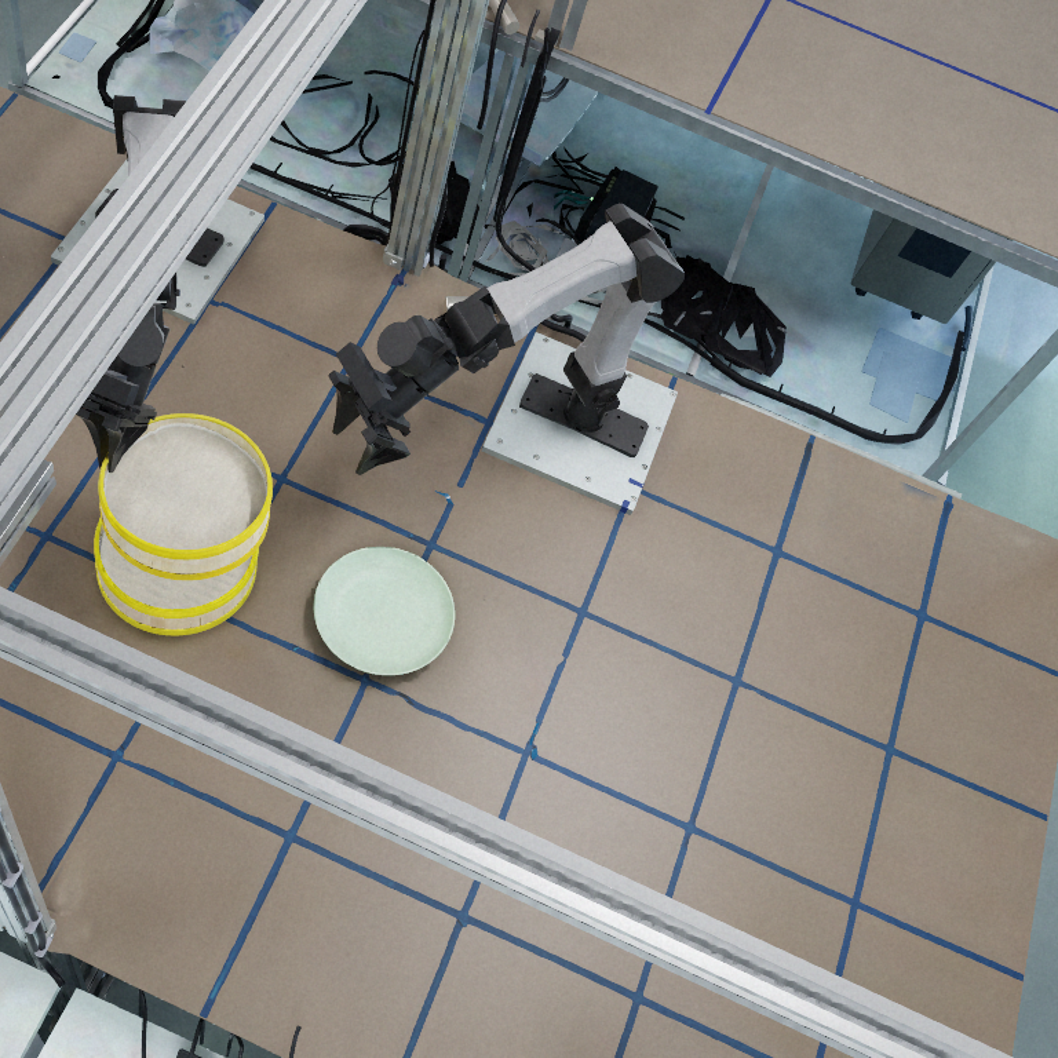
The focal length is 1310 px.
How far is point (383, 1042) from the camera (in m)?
1.575
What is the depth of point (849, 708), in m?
1.902
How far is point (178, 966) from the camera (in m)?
1.580
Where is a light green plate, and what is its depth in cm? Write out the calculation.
Position in the image: (357, 612)
Endpoints: (314, 610), (454, 610)
Span in the image = 454 - 314 = 140 px
Physical span ~ 19.7 cm
Distance = focal length * physical span / span in the image = 1310 * 19.7 / 140 = 184.3 cm
